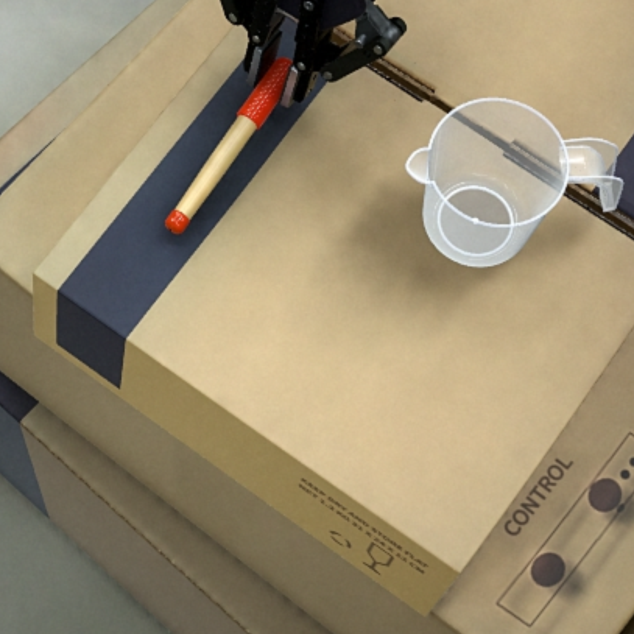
Operator: Tell me if the spot at (341, 120) is nearer to the camera than 290 cm. (yes/no)
Robot: yes
Operator: How far does the marker at (234, 136) lie from the point of view of this shot?
Robot: around 114.8 cm
Operator: Estimate how far the marker at (234, 136) lies from the clear plastic cup at (483, 212) in the physical scene.
Robot: around 16.2 cm
Operator: Looking at this photo, what's the depth of the spot at (211, 580)?
Robot: around 145.4 cm
